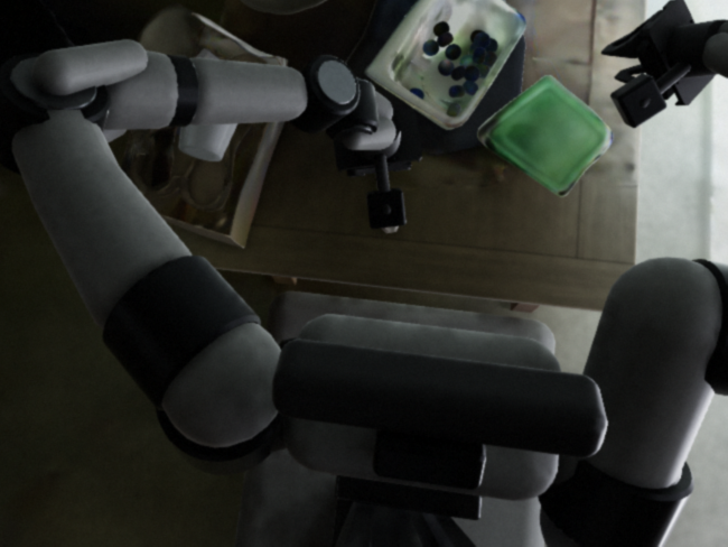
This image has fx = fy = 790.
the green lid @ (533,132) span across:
0.131 meters
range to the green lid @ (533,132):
1.023 meters
